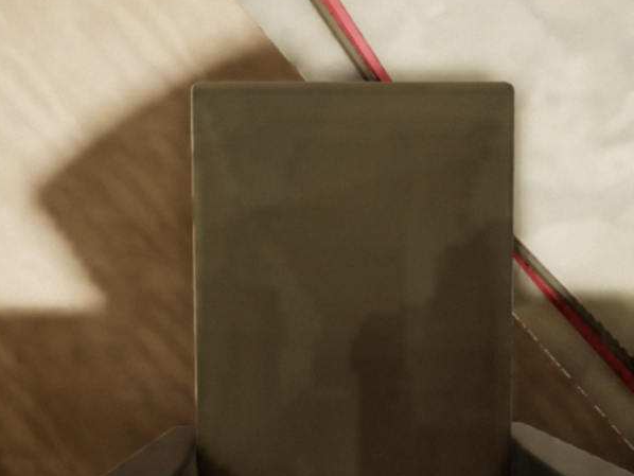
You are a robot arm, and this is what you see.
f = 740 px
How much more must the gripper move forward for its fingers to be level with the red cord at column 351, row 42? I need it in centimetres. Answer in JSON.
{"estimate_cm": 8.1}
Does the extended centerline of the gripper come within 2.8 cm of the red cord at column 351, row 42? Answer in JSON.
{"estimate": false}
